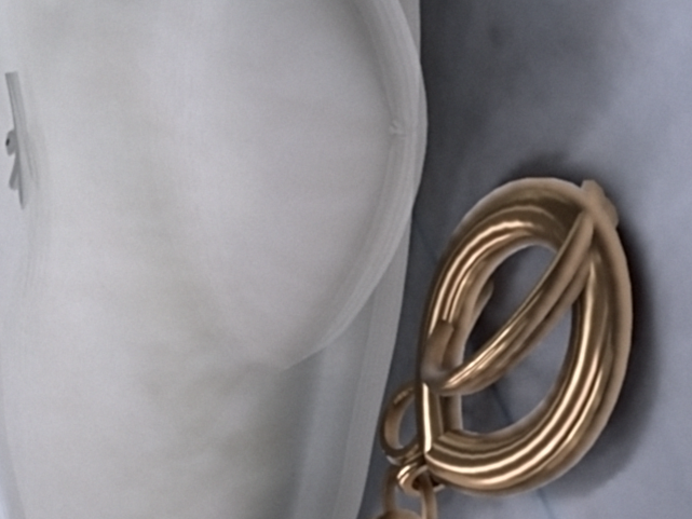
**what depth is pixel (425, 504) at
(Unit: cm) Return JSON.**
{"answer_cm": 11.0}

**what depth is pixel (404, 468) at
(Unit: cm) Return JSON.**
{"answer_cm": 10.9}

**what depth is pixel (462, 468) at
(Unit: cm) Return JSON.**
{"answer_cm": 10.3}

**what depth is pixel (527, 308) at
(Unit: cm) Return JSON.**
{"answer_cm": 8.8}

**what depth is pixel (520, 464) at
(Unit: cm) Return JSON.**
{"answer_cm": 9.7}

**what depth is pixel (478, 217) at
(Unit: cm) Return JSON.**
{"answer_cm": 10.1}

